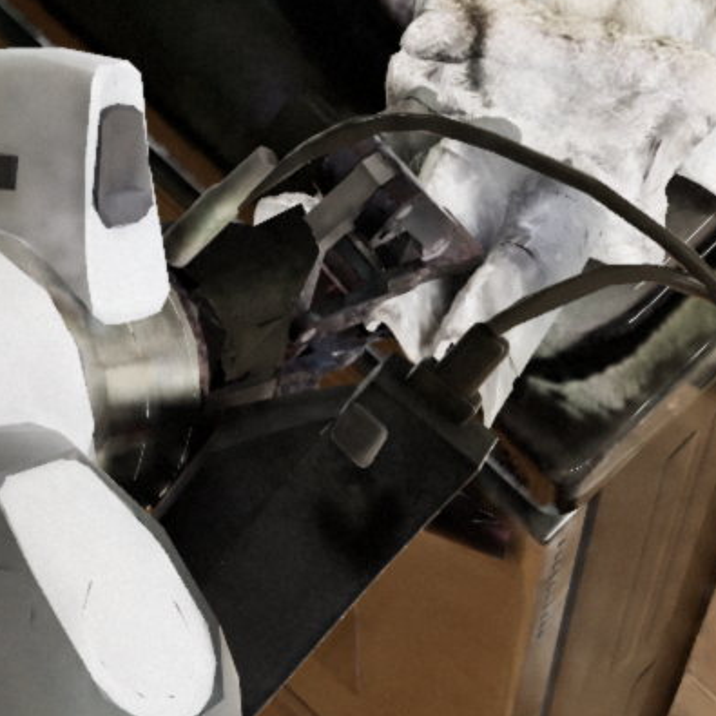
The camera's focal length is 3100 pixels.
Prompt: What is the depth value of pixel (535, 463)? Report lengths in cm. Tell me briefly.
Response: That's 100.1 centimeters.

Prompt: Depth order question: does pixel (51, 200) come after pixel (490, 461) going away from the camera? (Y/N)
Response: N

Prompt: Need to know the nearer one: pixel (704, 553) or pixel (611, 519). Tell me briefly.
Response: The closer one is pixel (611, 519).

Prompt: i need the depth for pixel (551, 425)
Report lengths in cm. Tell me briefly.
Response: About 100.1 centimeters.

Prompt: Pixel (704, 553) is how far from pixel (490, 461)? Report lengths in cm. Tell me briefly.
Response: About 34.0 centimeters.

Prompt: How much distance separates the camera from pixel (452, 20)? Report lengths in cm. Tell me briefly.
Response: 104.2 centimeters.

